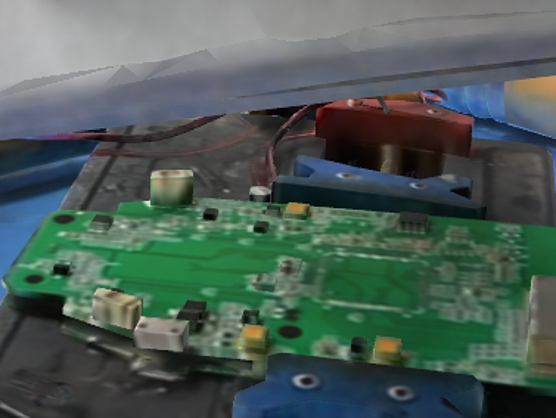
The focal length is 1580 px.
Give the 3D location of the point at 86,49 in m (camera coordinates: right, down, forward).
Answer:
(-0.016, -0.013, 0.134)

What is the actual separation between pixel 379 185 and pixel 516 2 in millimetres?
156

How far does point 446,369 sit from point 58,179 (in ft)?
0.425

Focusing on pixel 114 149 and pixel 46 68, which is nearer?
pixel 46 68

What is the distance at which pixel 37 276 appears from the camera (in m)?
0.260

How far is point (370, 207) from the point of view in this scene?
0.290 metres

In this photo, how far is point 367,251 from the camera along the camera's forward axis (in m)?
0.273

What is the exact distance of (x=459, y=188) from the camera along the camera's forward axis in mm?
297

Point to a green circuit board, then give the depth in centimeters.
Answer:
(505,309), 25.7 centimeters

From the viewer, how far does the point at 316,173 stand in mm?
296

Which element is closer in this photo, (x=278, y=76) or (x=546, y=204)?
(x=278, y=76)

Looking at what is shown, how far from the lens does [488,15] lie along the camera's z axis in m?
0.137

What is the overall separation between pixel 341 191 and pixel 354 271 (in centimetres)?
2.7

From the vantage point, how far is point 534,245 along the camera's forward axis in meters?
0.278

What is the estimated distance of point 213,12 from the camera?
12.7 cm

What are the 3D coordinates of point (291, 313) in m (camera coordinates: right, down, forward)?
(0.002, 0.017, 0.253)

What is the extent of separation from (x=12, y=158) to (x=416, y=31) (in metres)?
0.207

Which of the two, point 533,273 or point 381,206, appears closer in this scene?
point 533,273
